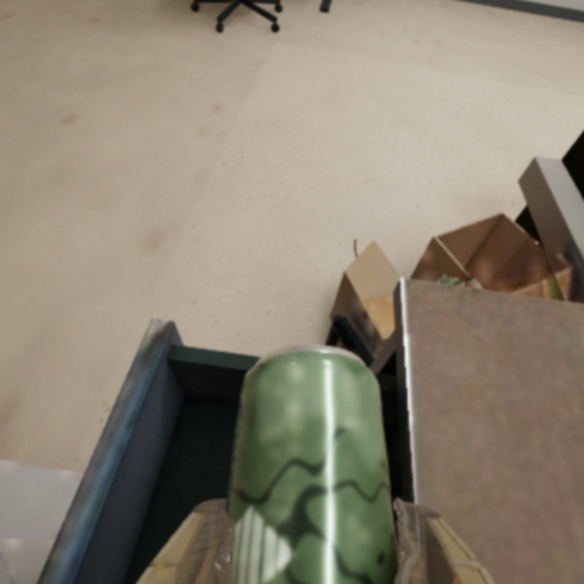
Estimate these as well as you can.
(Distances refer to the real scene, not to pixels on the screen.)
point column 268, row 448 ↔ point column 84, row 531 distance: 17.6 cm
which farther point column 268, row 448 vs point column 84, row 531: point column 84, row 531
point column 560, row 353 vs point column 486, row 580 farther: point column 560, row 353
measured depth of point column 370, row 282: 95.2 cm
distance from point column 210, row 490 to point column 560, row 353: 30.9 cm
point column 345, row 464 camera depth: 14.3 cm
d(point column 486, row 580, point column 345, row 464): 4.9 cm
